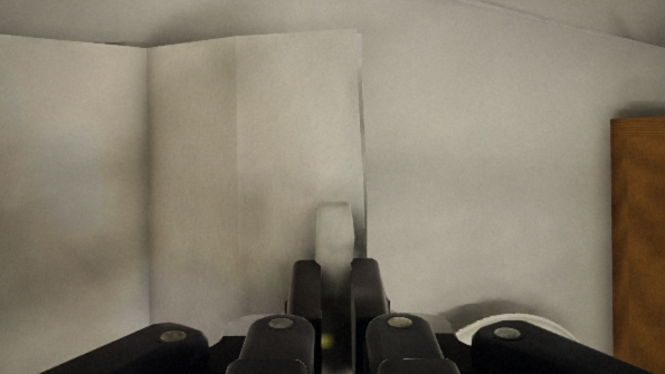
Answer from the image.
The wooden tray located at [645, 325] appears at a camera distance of 35.2 centimetres.
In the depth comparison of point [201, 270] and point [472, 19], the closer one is point [201, 270].
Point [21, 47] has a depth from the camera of 20.6 centimetres.
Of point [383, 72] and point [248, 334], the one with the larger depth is point [383, 72].
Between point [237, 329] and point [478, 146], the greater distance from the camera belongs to point [478, 146].
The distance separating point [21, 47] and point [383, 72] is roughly 12.1 centimetres.
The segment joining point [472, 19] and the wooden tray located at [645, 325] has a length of 15.1 centimetres.
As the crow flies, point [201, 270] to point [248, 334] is 7.1 centimetres.
